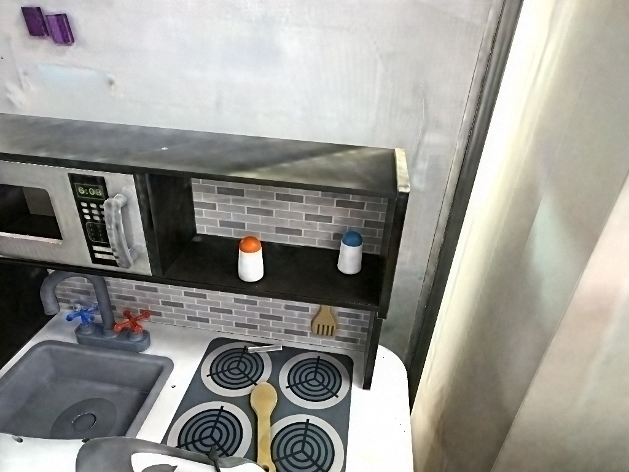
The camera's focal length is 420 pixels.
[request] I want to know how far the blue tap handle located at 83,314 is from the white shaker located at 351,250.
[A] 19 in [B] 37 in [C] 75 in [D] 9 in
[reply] A
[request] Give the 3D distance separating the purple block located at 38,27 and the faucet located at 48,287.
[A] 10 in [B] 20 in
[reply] B
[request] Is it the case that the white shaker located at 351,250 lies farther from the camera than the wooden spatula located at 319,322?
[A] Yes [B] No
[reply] B
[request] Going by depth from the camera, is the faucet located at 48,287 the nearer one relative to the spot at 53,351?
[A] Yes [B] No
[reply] A
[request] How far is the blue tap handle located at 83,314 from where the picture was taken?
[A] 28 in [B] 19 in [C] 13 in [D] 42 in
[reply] A
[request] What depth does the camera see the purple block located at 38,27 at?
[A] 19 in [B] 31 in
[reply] B
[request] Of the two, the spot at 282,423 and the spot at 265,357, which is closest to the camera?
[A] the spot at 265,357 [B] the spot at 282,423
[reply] B
